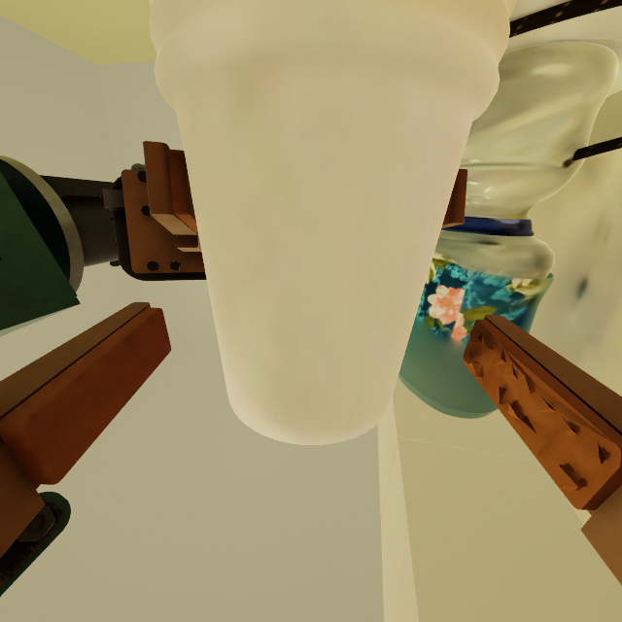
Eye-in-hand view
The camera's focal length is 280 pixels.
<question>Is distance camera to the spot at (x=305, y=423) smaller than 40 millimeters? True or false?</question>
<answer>False</answer>
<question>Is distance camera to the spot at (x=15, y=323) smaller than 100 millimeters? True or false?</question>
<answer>False</answer>
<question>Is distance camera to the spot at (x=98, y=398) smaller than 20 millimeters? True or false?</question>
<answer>False</answer>
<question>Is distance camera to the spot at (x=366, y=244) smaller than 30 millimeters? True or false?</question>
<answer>False</answer>
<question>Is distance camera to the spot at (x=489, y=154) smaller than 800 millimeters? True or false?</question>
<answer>True</answer>
